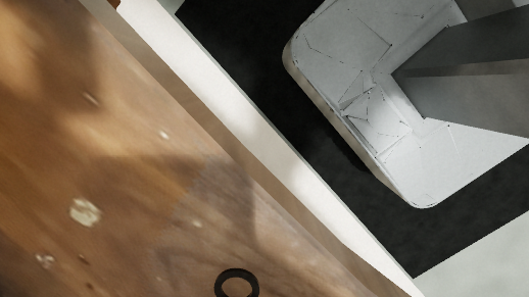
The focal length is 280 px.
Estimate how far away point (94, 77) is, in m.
0.093
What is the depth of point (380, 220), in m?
0.924
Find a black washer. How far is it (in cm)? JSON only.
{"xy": [221, 278], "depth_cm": 11.7}
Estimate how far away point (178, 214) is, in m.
0.111
